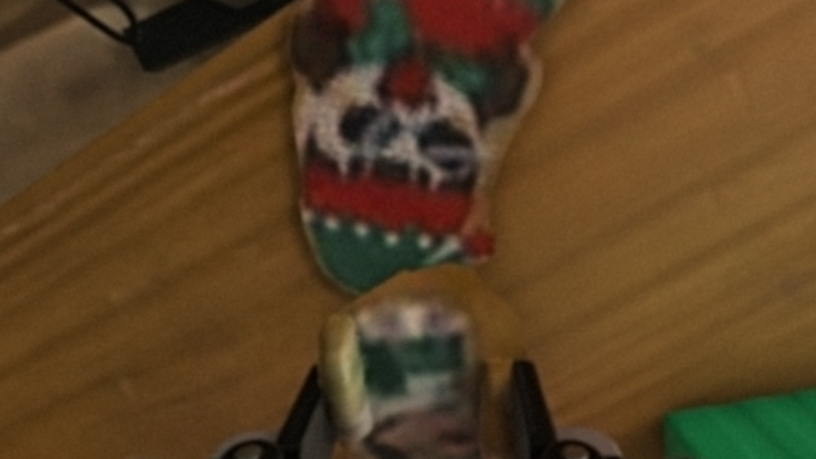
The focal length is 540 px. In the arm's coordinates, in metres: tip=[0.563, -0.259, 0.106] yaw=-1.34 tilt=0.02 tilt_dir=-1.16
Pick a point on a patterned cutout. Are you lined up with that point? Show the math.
Patterned cutout: pixel (446, 100)
Going straight down, the gripper lands at: (427, 323)
Error right in the picture: about 0.008 m
Error up in the picture: about 0.076 m
Picture right, in the arm's axes = (cos(yaw), sin(yaw)) = (cos(-1.34), sin(-1.34)) = (0.229, -0.973)
Picture up, in the arm's axes = (-sin(yaw), cos(yaw)) = (0.973, 0.229)
Move = error right * picture right + error up * picture up = 0.008 * (0.229, -0.973) + 0.076 * (0.973, 0.229) = (0.076, 0.010) m
Target = tip + move = (0.563, -0.259) + (0.076, 0.010) = (0.639, -0.249) m
Length of the move = sqrt(0.076^2 + 0.010^2) = 0.077 m
Lined up (within 0.02 m)? 0.077 >= 0.02, so no
